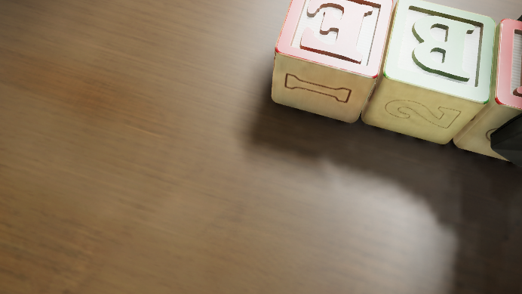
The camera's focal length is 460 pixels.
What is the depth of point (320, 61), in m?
0.128
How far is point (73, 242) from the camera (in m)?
0.133
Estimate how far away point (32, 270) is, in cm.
12.9
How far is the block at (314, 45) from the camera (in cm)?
13.0
